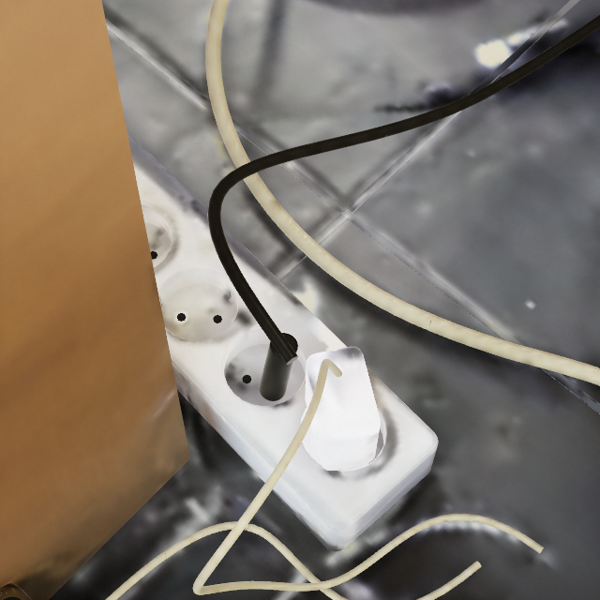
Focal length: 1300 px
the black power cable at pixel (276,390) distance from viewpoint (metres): 0.56
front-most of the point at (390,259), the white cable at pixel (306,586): white cable at pixel (306,586)
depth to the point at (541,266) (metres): 0.64
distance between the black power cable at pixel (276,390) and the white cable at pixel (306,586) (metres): 0.08
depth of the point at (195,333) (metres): 0.60
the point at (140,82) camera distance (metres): 0.69
